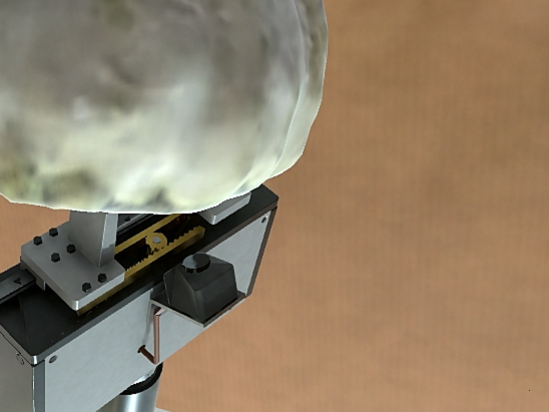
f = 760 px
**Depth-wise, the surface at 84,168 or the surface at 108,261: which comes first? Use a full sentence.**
Between the surface at 84,168 and the surface at 108,261, the one more in the foreground is the surface at 84,168.

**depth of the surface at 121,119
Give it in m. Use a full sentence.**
Measured from the camera, the surface at 121,119 is 0.153 metres away.

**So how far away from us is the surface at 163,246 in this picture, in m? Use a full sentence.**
The distance between the lens and the surface at 163,246 is 0.346 metres.

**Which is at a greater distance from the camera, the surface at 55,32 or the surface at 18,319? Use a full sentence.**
When the surface at 55,32 and the surface at 18,319 are compared by camera distance, the farther is the surface at 18,319.

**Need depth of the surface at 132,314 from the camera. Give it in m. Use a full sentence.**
The camera is separated from the surface at 132,314 by 0.344 metres.

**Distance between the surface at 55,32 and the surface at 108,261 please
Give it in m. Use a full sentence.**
Measured point to point, the surface at 55,32 and the surface at 108,261 are 0.185 metres apart.

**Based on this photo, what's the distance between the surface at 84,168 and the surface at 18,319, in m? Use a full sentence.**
The real-world distance between the surface at 84,168 and the surface at 18,319 is approximately 0.172 metres.

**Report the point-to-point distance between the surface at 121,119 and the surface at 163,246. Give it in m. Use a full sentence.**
The Euclidean distance from the surface at 121,119 to the surface at 163,246 measures 0.198 metres.

